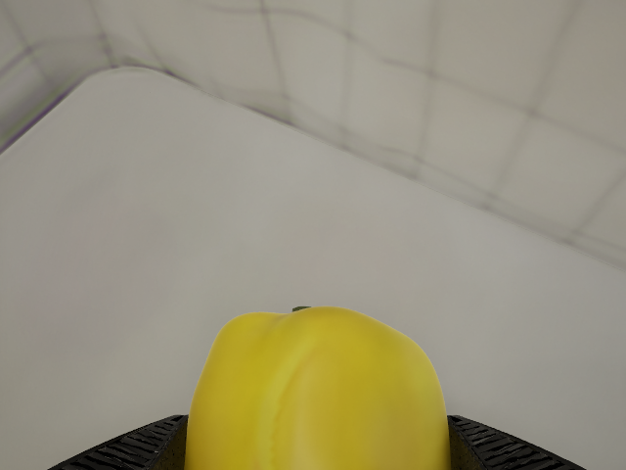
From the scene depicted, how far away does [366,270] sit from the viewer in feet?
0.871

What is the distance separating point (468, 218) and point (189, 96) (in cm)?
18.9

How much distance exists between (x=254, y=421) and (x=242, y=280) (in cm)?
14.1

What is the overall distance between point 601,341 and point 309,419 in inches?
7.31

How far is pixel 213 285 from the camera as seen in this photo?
0.858 ft

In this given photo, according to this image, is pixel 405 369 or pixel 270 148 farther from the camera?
pixel 270 148

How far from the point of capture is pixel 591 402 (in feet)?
0.756

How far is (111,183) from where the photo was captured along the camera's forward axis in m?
0.296

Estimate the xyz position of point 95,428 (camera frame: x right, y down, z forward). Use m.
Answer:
(-0.094, 0.084, 0.225)

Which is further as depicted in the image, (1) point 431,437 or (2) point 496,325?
(2) point 496,325

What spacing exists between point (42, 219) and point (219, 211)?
96 millimetres

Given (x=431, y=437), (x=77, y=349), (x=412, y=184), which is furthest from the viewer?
(x=412, y=184)

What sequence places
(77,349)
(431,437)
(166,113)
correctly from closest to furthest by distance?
1. (431,437)
2. (77,349)
3. (166,113)

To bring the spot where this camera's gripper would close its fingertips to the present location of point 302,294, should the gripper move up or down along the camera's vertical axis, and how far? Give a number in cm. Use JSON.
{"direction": "up", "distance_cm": 2.8}

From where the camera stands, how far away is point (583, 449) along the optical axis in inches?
8.67

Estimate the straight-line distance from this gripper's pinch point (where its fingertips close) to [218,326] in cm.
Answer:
9.2

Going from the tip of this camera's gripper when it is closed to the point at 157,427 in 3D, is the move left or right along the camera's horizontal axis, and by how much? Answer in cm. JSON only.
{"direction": "left", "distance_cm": 4.5}

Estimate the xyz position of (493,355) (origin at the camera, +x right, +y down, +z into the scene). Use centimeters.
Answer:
(8.4, 5.6, 24.2)

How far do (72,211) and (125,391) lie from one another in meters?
0.109

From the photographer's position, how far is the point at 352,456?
117mm

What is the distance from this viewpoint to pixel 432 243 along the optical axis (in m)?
0.274

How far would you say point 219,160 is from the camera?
30.4 cm

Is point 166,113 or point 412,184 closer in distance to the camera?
point 412,184

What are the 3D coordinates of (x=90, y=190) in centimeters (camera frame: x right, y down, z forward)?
(-12.6, -2.5, 29.3)

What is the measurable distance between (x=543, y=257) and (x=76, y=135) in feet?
0.906

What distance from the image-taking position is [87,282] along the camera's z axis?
0.263 metres

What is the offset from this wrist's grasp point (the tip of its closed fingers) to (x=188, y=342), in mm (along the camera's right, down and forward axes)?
(-60, -7, 74)
